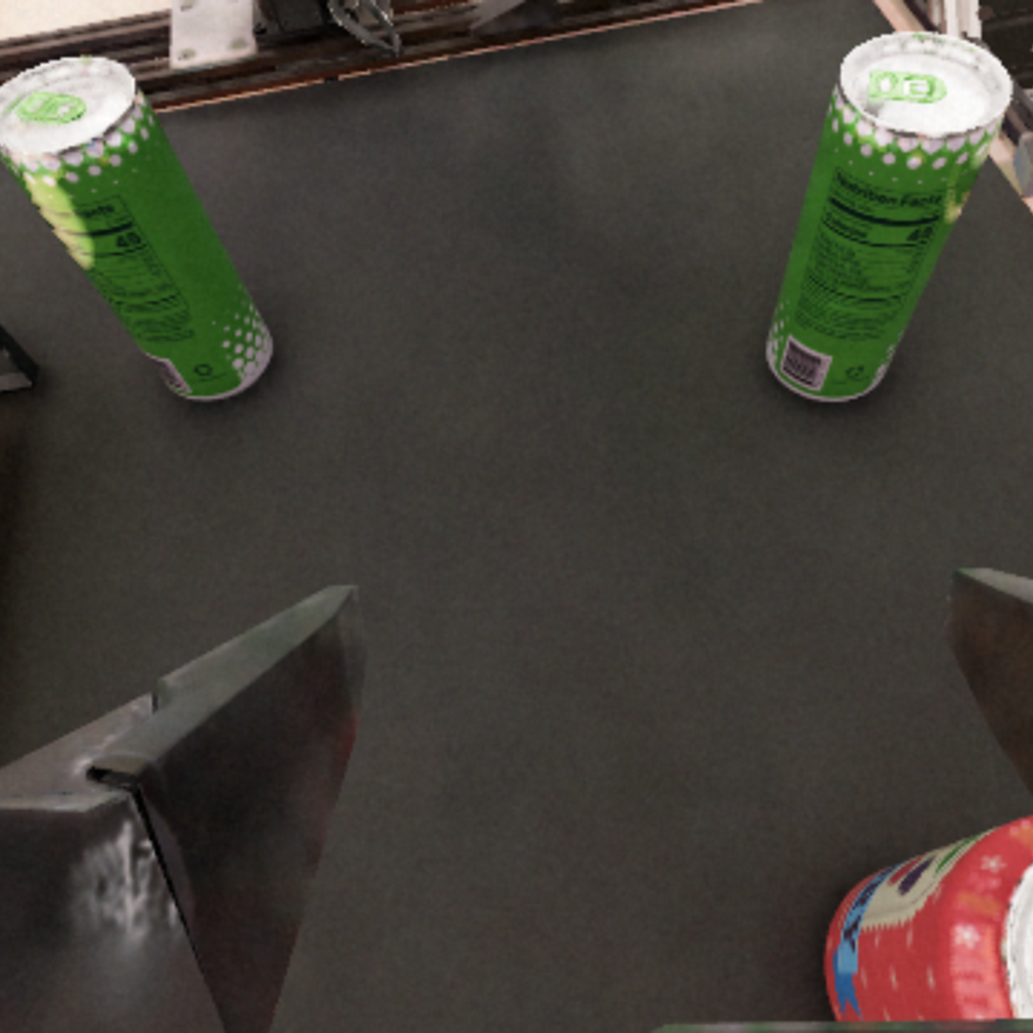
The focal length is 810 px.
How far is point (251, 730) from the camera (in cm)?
7.8
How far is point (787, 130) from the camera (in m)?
0.453
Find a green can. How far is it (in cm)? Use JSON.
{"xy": [945, 116], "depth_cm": 25.1}
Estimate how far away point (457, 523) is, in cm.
34.2
